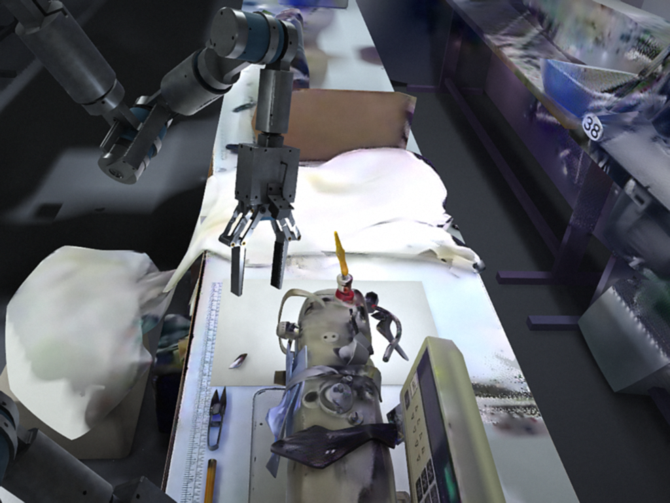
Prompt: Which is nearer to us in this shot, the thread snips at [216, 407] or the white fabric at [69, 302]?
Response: The thread snips

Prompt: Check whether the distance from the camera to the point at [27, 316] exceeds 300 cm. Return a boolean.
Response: False

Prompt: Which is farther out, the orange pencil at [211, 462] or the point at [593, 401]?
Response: The point at [593, 401]

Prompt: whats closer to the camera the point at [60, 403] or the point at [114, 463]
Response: The point at [60, 403]

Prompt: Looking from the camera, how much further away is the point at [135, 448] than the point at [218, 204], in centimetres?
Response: 37 cm

